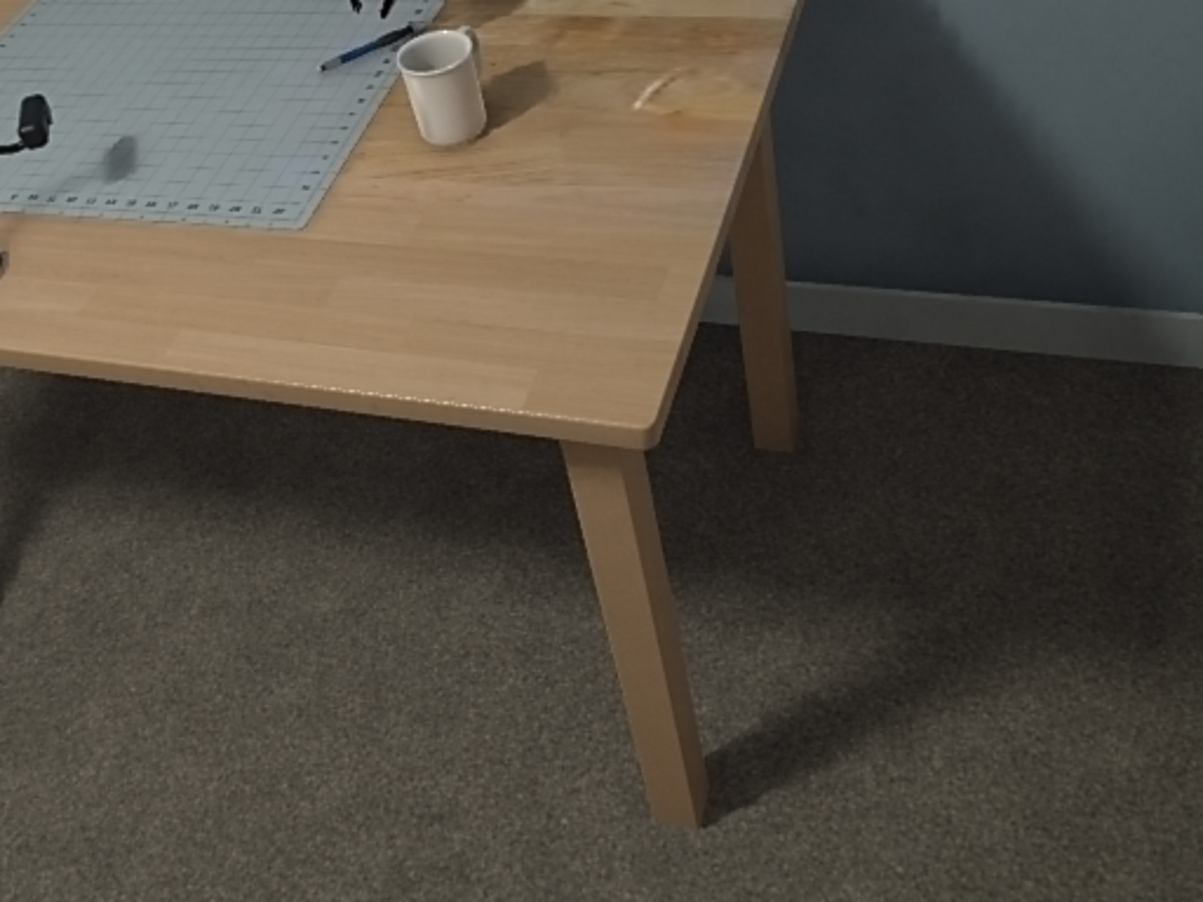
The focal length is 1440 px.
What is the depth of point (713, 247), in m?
1.263
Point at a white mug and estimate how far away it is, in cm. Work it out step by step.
Position in the image: (447, 76)
Opposite edges: (433, 32), (460, 142)
Apparent span = √((460 − 433)² + (142 − 32)²) = 113 px
Actual span ≈ 11.5 cm
Distance from the camera = focal length × actual span / apparent span = 1440 × 11.5 / 113 = 146.5 cm
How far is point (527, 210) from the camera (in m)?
1.361
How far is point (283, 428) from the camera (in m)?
2.278
